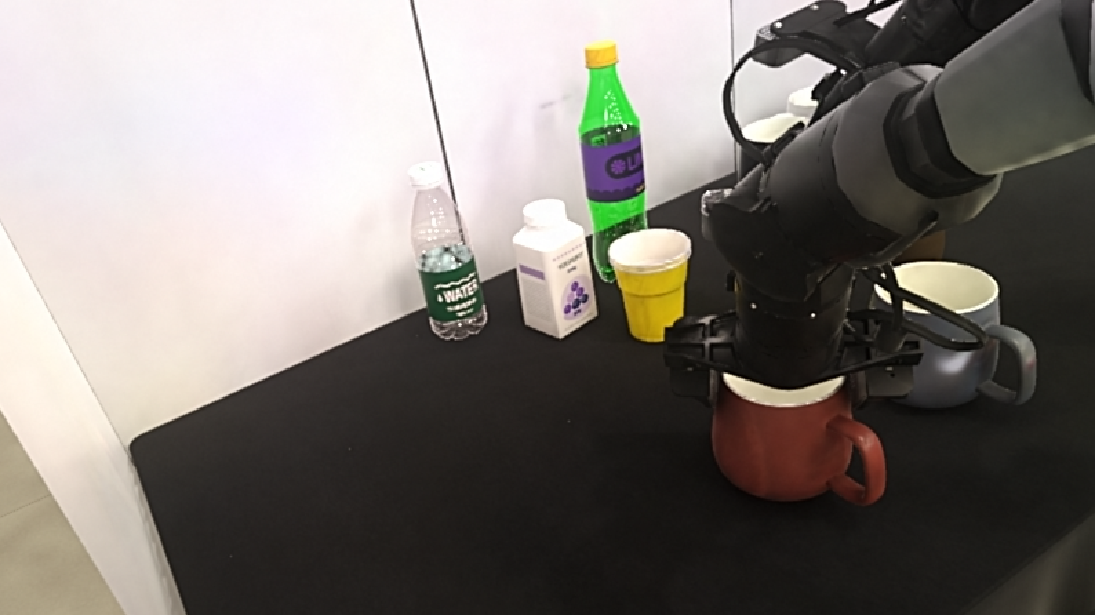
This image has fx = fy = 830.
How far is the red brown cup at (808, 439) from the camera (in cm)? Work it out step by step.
Physical size ≈ 10.9 cm
Opposite edges: (711, 437), (878, 441)
Size in pixels = √((878 - 711)² + (441 - 437)²) = 167 px
Distance from the camera = focal length × physical size / size in pixels = 830 × 10.9 / 167 = 54.2 cm
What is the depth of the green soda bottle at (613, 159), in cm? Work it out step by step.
Physical size ≈ 6.0 cm
Opposite edges: (582, 164), (642, 156)
Size in pixels = √((642 - 582)² + (164 - 156)²) = 61 px
Distance from the camera = focal length × physical size / size in pixels = 830 × 6.0 / 61 = 81.6 cm
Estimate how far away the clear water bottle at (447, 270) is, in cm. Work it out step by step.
Physical size ≈ 17.9 cm
Opposite edges: (422, 164), (463, 337)
Size in pixels = √((463 - 422)² + (337 - 164)²) = 178 px
Distance from the camera = focal length × physical size / size in pixels = 830 × 17.9 / 178 = 83.5 cm
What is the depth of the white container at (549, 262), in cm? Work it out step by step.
Physical size ≈ 13.5 cm
Opposite edges: (541, 200), (564, 336)
Size in pixels = √((564 - 541)² + (336 - 200)²) = 138 px
Distance from the camera = focal length × physical size / size in pixels = 830 × 13.5 / 138 = 81.2 cm
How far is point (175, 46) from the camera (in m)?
0.70
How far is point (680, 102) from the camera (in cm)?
100.4
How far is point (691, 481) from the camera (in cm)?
61.6
